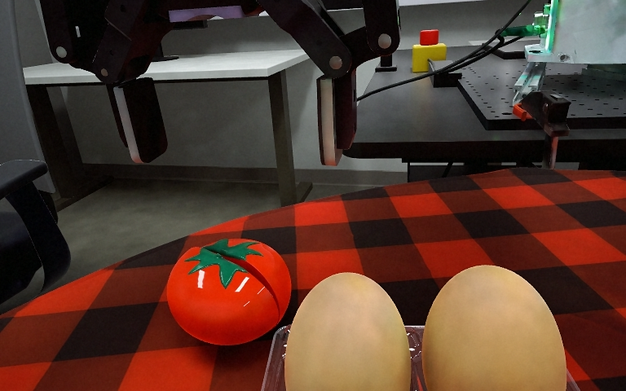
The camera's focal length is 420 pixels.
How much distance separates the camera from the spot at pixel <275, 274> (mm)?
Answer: 195 mm from the camera.
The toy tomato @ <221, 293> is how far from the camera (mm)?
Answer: 184 mm from the camera.
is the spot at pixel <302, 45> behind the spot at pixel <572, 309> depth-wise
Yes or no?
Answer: no
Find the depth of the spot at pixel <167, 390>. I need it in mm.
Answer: 186 mm or so.
